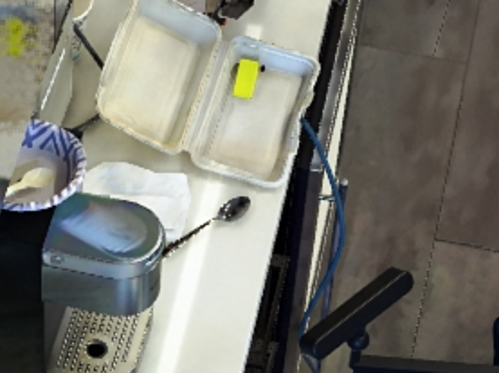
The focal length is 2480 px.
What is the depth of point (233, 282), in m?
3.549
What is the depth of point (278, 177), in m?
3.653
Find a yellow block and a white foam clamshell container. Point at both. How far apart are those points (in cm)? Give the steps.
Yellow block: pixel (245, 72), depth ~ 374.0 cm
White foam clamshell container: pixel (172, 65), depth ~ 373.9 cm
Gap across the image ~ 11.2 cm
Depth gap = 374.0 - 373.9 = 0.1 cm
Straight-line distance = sqrt(gap across the image**2 + depth gap**2) = sqrt(11.2**2 + 0.1**2) = 11.2 cm
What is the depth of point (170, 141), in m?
3.697
